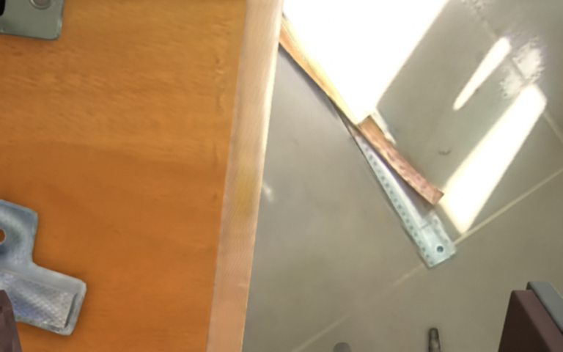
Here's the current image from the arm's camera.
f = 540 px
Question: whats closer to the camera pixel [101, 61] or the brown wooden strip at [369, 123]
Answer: pixel [101, 61]

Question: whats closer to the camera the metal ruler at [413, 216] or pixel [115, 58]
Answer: pixel [115, 58]

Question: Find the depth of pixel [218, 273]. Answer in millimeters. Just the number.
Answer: 188

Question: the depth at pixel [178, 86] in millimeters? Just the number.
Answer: 184

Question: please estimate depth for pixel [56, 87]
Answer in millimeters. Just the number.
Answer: 184

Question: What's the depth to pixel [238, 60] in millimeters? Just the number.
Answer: 183

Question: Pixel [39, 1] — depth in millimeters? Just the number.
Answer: 181

